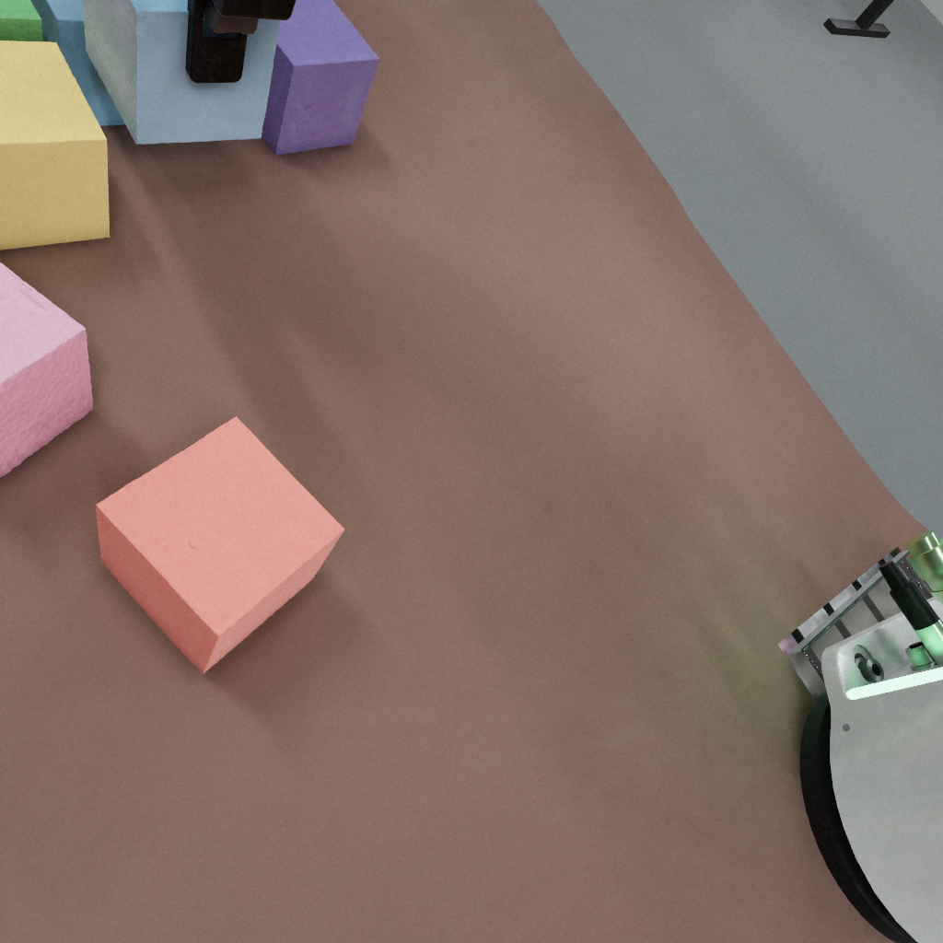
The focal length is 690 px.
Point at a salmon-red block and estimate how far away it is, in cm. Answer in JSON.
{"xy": [207, 565], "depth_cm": 23.5}
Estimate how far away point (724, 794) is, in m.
0.348
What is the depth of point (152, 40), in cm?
27.0
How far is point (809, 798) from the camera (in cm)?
36.4
